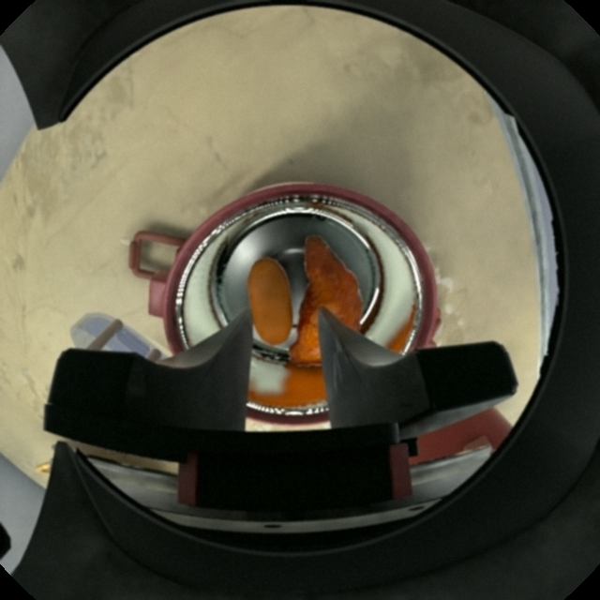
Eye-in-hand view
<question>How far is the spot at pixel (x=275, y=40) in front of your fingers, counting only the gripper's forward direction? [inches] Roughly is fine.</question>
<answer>Looks like 4 in.</answer>
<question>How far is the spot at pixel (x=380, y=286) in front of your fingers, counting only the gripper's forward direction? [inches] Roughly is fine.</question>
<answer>Looks like 1 in.</answer>
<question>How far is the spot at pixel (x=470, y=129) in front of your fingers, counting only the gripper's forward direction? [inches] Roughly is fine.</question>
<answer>Looks like 4 in.</answer>
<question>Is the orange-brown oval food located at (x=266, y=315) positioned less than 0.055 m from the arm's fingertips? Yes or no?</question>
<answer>yes</answer>
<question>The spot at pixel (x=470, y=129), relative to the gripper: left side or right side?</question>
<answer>Right, as far as I can tell.</answer>
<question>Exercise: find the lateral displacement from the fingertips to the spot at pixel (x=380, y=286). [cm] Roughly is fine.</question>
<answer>Looks like 7 cm to the right.</answer>
